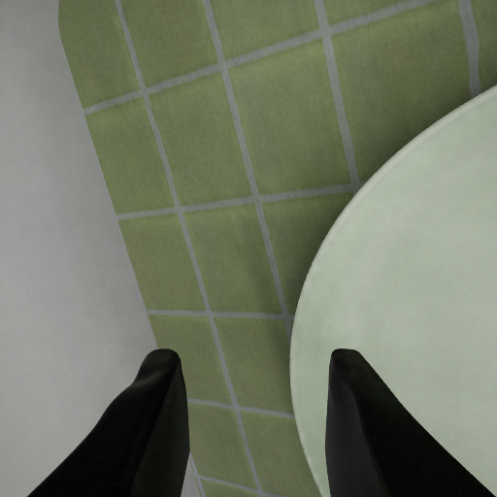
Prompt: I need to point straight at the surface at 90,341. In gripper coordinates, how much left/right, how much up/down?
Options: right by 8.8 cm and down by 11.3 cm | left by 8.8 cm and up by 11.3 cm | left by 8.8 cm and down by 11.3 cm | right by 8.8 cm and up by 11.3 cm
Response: left by 8.8 cm and down by 11.3 cm

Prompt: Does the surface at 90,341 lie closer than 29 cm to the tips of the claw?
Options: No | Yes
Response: Yes

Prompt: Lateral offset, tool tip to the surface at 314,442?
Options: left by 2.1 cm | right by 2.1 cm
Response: right by 2.1 cm

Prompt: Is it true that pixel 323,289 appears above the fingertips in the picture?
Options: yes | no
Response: yes

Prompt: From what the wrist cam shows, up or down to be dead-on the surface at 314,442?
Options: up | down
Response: down

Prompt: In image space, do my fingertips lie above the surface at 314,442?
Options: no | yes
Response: yes

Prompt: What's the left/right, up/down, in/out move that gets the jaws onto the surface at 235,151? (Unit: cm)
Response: Left by 0.4 cm, up by 1.2 cm and forward by 10.9 cm

